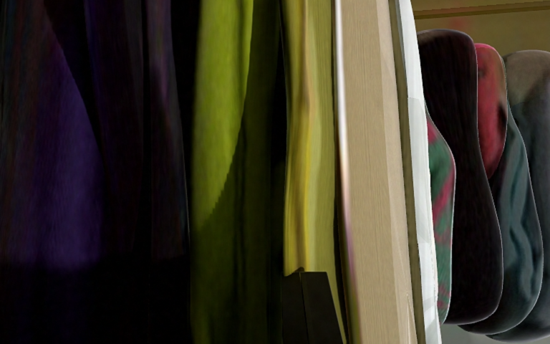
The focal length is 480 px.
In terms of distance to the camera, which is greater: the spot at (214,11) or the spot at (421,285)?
The spot at (421,285)
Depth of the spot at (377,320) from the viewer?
Approx. 15.0 centimeters
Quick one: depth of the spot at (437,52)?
Approx. 52.3 centimeters
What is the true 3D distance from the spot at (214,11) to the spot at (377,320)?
Approx. 10.4 centimeters
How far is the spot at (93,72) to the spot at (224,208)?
Approx. 5.1 centimeters
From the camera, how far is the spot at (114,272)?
Approx. 13.8 centimeters
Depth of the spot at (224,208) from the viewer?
Approx. 13.2 centimeters
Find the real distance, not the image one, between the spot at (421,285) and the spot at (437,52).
Approx. 36.1 centimeters
